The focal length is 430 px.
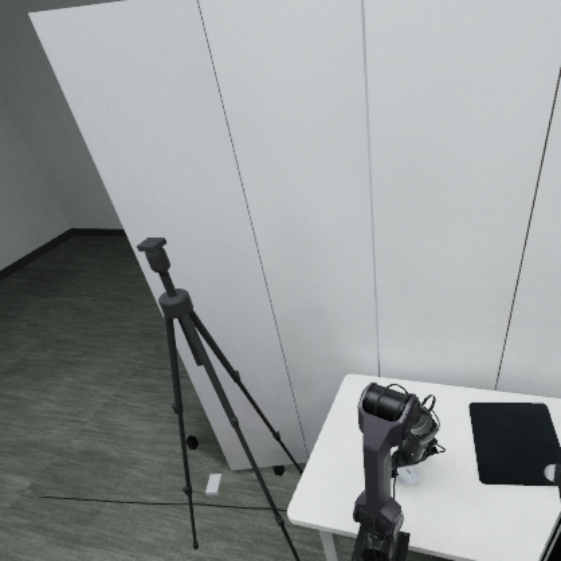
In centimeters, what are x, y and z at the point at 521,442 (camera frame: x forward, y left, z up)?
(108.4, -70.4, -47.3)

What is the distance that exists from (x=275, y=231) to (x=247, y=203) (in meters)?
0.115

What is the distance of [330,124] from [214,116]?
34.2 centimetres

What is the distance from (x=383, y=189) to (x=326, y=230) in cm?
21.5

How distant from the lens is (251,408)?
5.998 ft

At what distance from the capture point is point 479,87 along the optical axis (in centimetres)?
101.7

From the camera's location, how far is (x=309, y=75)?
46.25 inches

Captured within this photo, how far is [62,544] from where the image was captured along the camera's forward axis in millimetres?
1935

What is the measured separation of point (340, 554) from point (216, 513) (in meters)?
0.900

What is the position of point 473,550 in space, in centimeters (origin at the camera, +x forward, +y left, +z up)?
(84.2, -46.0, -64.5)

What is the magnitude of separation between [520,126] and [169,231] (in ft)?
3.325

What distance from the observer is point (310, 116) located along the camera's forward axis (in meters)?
1.215

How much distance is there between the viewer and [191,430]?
244.5cm

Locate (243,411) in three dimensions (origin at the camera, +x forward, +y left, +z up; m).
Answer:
(1.838, 0.143, -0.602)

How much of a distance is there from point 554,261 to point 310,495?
0.911 meters

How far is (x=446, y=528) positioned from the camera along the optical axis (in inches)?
35.76

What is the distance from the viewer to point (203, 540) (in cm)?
179.0

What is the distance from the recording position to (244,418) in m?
1.857
